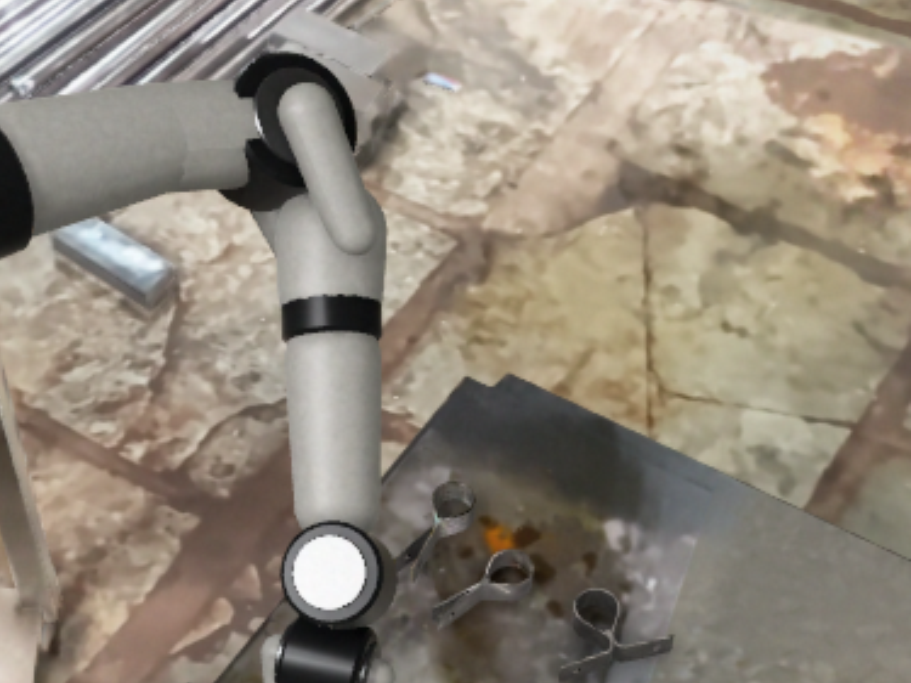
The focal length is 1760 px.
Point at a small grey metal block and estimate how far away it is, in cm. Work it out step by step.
Position in the image: (81, 239)
Endpoints: (99, 277), (125, 236)
Size in pixels = √((125 − 99)² + (277 − 236)²) = 49 px
Actual size ≈ 8.1 cm
Distance = focal length × actual size / size in pixels = 1760 × 8.1 / 49 = 290.9 cm
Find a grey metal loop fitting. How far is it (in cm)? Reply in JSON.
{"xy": [506, 560], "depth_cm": 148.4}
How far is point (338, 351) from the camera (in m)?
1.085
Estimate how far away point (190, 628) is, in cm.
238.7
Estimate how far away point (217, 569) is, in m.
2.444
